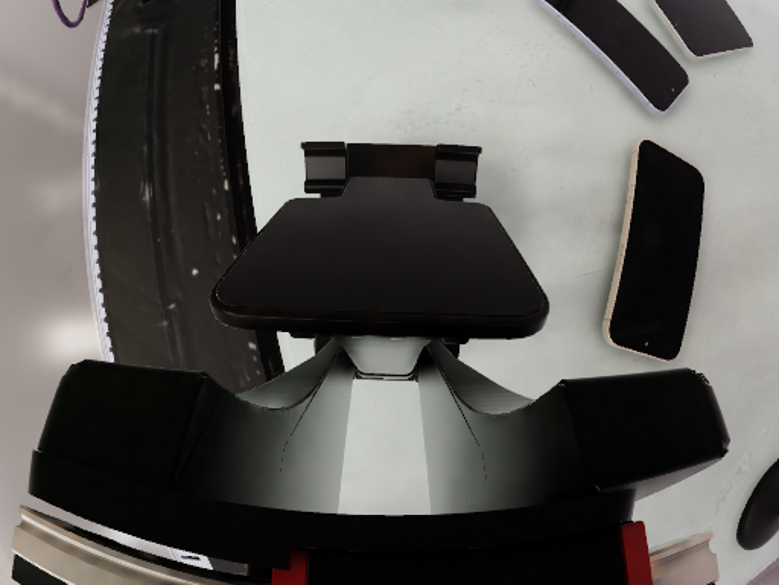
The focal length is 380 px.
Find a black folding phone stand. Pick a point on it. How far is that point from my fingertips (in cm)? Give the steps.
Where the fingertips would meet: pixel (384, 324), depth ≈ 14.1 cm
Black folding phone stand: pixel (413, 284), depth ≈ 6.9 cm
Ahead = object depth - fingertip depth = 6.9 - 14.1 = -7.2 cm
Right of the fingertips ≈ 0.6 cm
Down from the fingertips ≈ -1.3 cm
Total distance = √(ahead² + right² + down²) = √((-7.2)² + 0.6² + (-1.3)²) = 7.3 cm
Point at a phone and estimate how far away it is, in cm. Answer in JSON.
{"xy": [633, 60], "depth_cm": 20.9}
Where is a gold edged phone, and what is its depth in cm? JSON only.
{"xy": [654, 197], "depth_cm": 21.1}
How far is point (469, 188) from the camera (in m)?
0.137
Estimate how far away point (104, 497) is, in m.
0.023
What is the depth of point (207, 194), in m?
0.221
